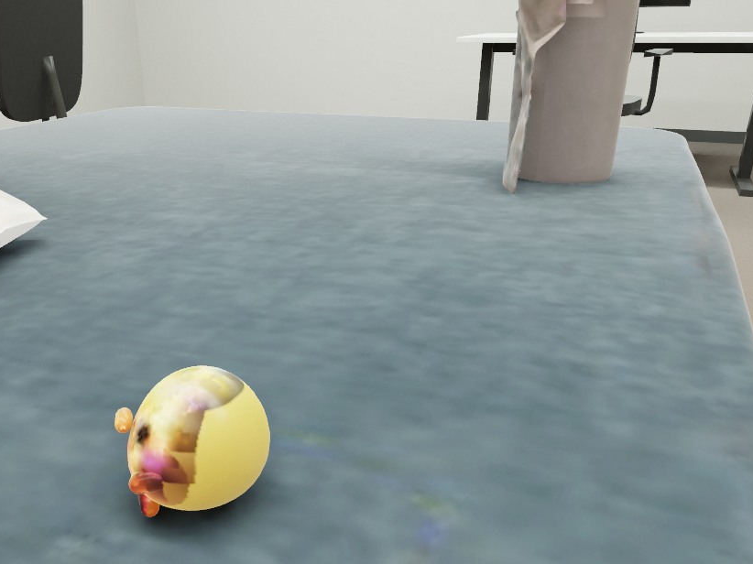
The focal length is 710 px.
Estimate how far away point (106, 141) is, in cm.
73.1
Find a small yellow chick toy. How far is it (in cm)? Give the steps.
Position in the image: (189, 429)
Edges: (127, 455), (267, 421)
Apparent size = √((267 − 127)² + (455 − 421)²) = 144 px
True size ≈ 3.5 cm
Distance from the camera = focal length × true size ÷ apparent size = 710 × 3.5 ÷ 144 = 17.3 cm
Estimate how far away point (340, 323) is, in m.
0.29
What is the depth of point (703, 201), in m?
0.47
